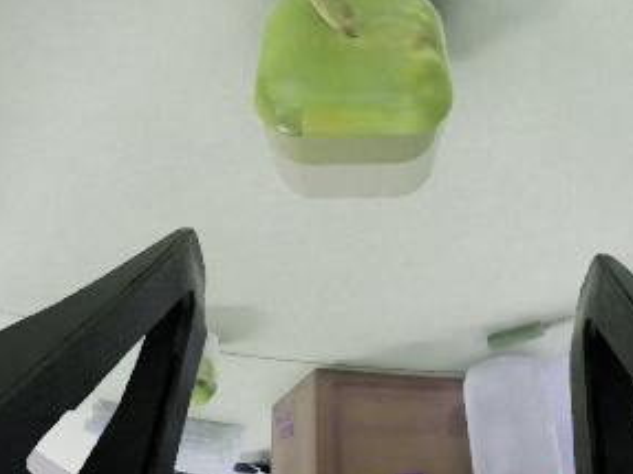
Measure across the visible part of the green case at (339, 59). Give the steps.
Actual span ~ 4.8 cm
Opposite edges: (261, 28), (451, 103)
Span in pixels = sqrt((451 - 261)**2 + (103 - 28)**2) = 204 px
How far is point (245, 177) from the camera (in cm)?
20.6
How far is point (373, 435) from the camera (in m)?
0.371
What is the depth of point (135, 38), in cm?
15.1
